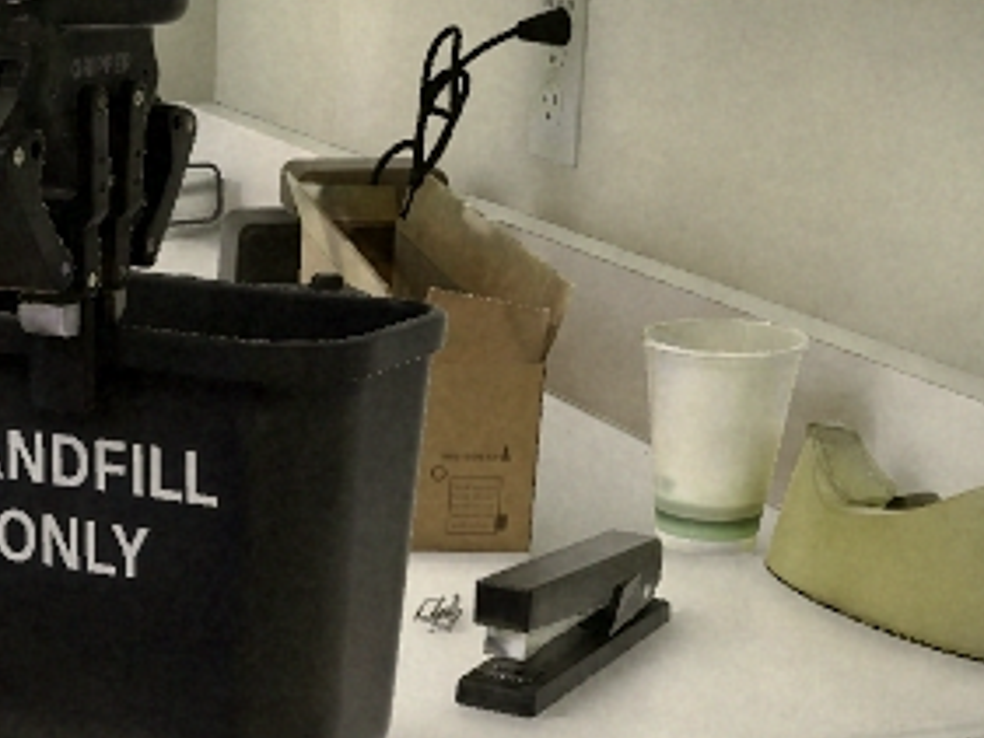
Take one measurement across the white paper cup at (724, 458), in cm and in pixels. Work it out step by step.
Actual size ≈ 13.0 cm
Edges: (724, 319), (724, 556)
Size in the image = 556 - 319 = 237 px
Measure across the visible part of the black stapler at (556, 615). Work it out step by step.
Actual size ≈ 5.8 cm
Edges: (535, 560), (581, 681)
Size in the image = √((581 - 535)² + (681 - 560)²) = 129 px
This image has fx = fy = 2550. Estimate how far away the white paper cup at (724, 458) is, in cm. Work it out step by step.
Distance = focal length · actual size / size in the image = 2550 · 13.0 / 237 = 139.9 cm
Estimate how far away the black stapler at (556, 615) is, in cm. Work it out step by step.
Distance = focal length · actual size / size in the image = 2550 · 5.8 / 129 = 114.7 cm
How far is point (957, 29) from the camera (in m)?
1.28
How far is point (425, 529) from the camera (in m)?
1.31
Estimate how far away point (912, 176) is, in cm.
132.5
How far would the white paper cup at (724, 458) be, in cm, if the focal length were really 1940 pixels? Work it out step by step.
Distance = focal length · actual size / size in the image = 1940 · 13.0 / 237 = 106.4 cm
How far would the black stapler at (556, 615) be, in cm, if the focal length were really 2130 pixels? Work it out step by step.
Distance = focal length · actual size / size in the image = 2130 · 5.8 / 129 = 95.8 cm
